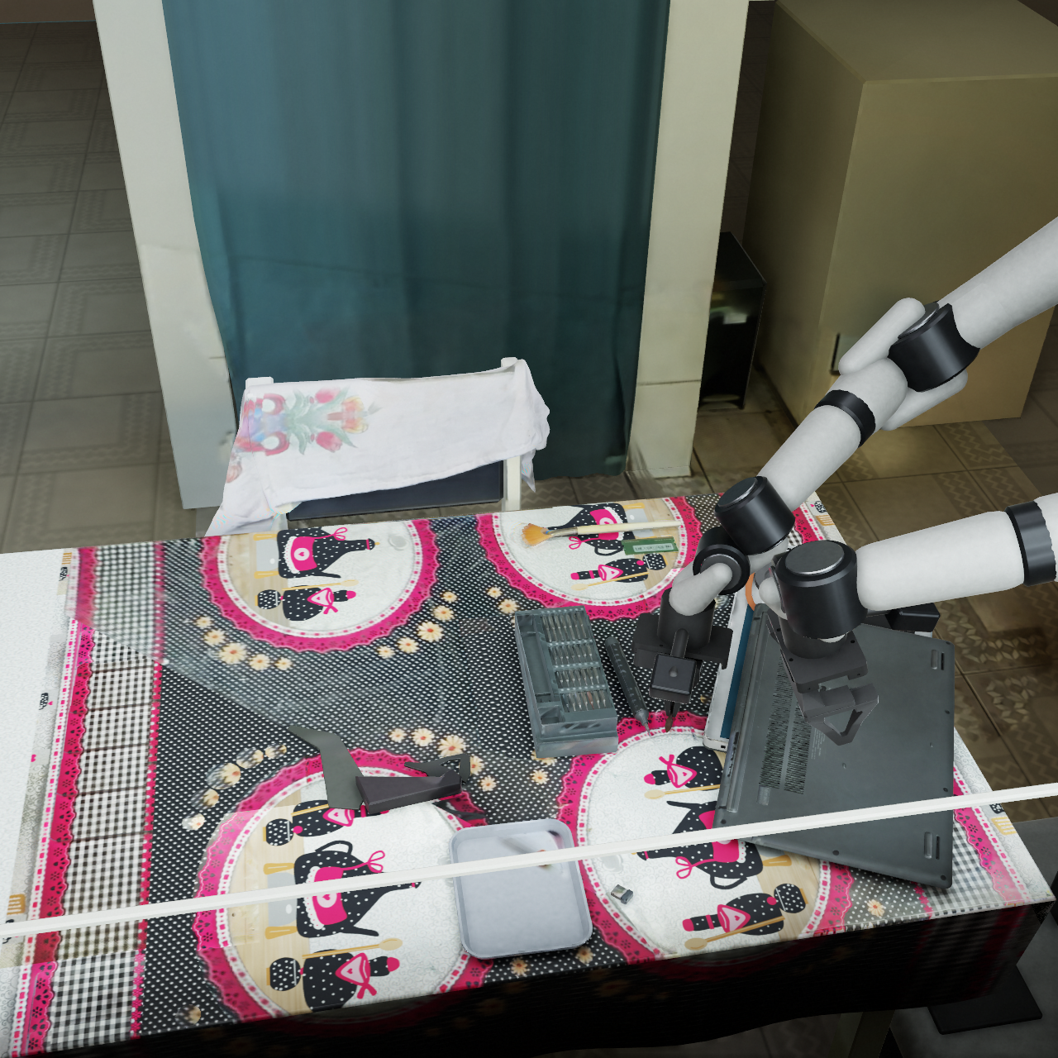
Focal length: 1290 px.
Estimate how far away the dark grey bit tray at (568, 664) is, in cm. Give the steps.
Real size ≈ 8.5 cm
Edge pixels: (527, 679), (601, 662)
Apparent size = √((601 - 527)² + (679 - 662)²) = 76 px
Depth = focal length × real size / apparent size = 1290 × 8.5 / 76 = 144.3 cm
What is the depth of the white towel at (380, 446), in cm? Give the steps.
Real size ≈ 44.3 cm
Edge pixels: (229, 461), (549, 430)
Apparent size = √((549 - 229)² + (461 - 430)²) = 321 px
Depth = focal length × real size / apparent size = 1290 × 44.3 / 321 = 178.0 cm
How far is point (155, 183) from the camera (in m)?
2.44
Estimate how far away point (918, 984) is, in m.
1.32
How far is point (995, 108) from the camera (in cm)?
274.0
